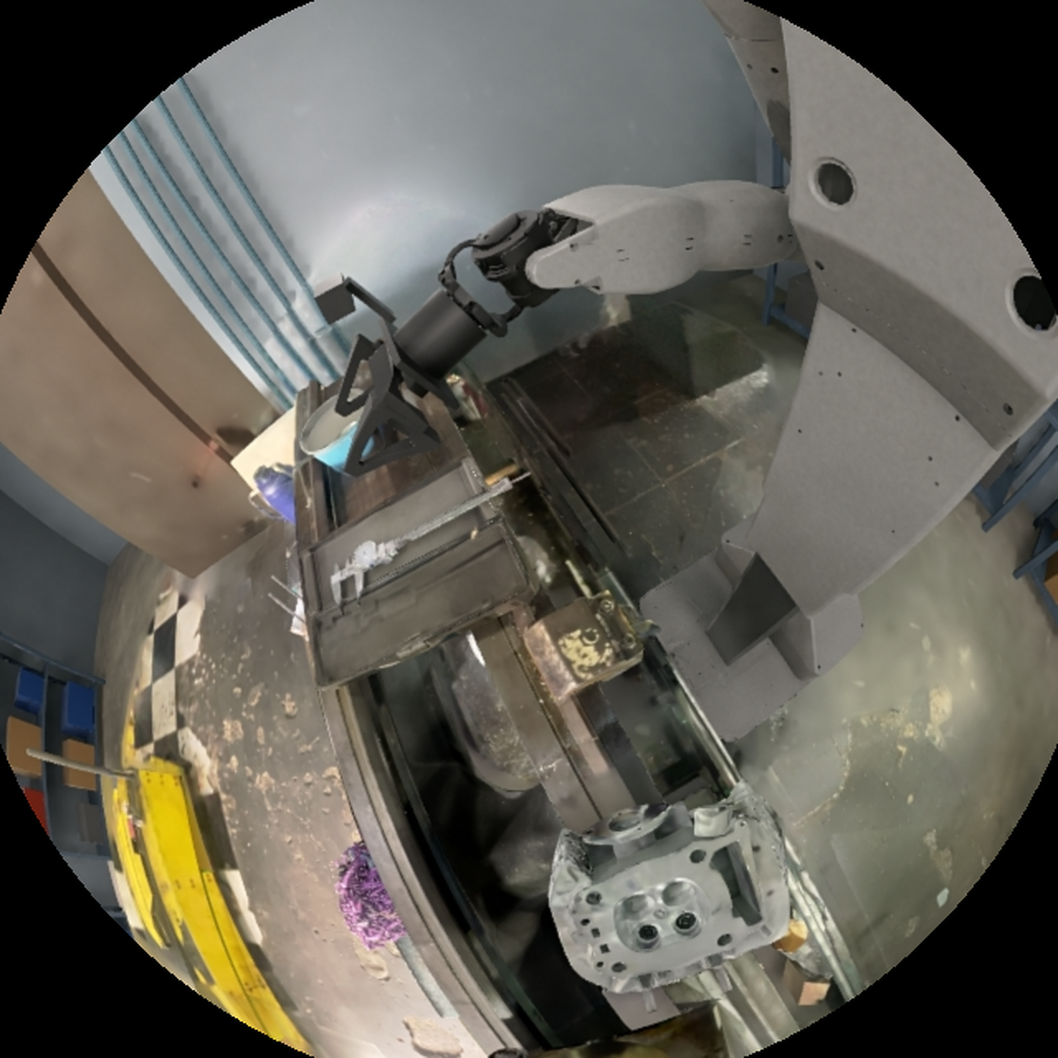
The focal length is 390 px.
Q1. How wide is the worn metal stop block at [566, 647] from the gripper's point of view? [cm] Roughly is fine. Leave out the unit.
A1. 10

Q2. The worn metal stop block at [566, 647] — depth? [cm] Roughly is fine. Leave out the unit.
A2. 37

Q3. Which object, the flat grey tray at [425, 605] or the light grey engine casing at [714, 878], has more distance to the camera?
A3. flat grey tray

